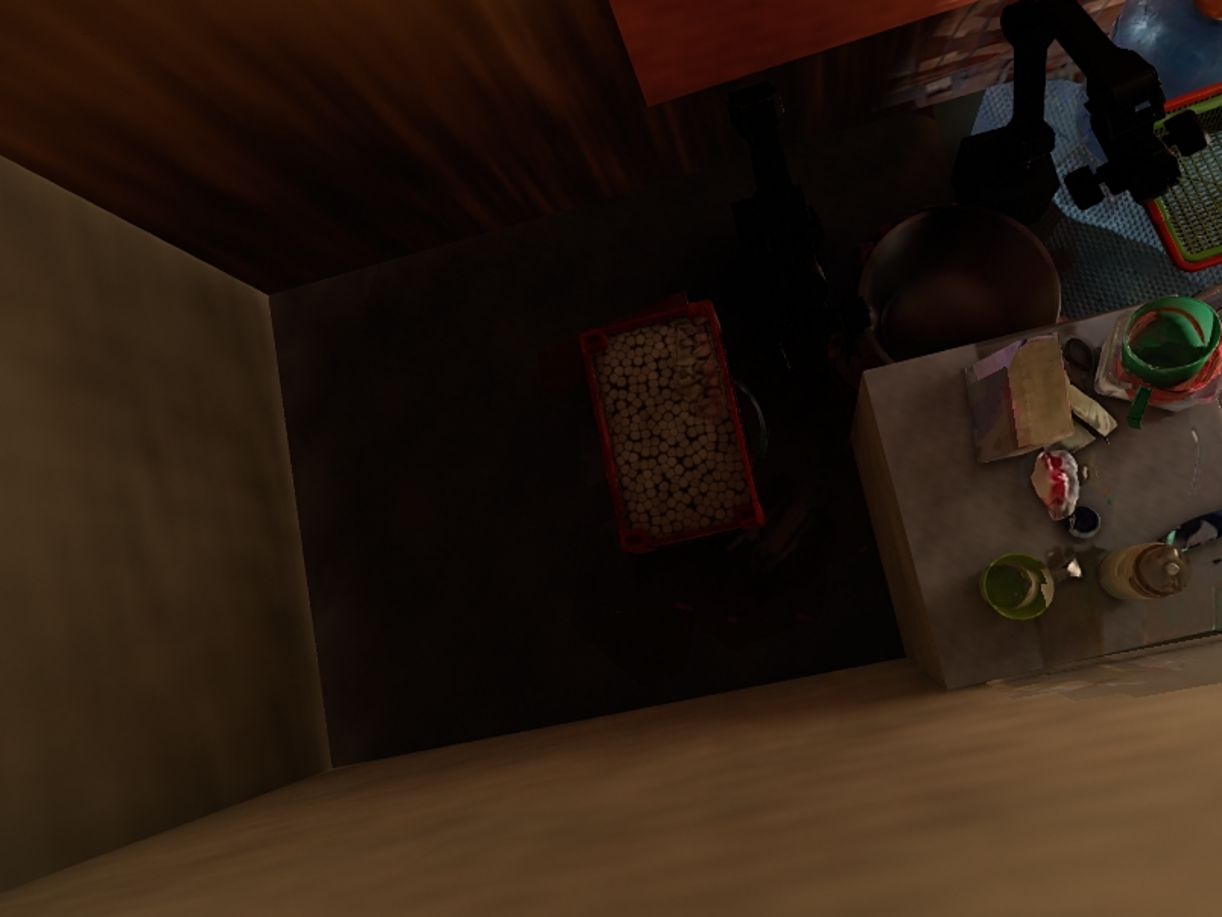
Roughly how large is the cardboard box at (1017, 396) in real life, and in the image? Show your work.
Physical span: about 13.9 cm
Edge pixels: (1009, 345), (1026, 453)
Span in the image = sqrt((1026 - 1009)^2 + (453 - 345)^2) = 109 px
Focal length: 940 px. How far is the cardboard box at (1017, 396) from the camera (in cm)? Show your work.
Distance from the camera = focal length * physical span / span in the image = 940 * 13.9 / 109 = 119.9 cm
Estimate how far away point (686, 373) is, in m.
1.716
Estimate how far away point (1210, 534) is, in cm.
117.3
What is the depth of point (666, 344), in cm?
173.2
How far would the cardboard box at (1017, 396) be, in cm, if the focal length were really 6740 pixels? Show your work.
Distance from the camera = focal length * physical span / span in the image = 6740 * 13.9 / 109 = 859.5 cm
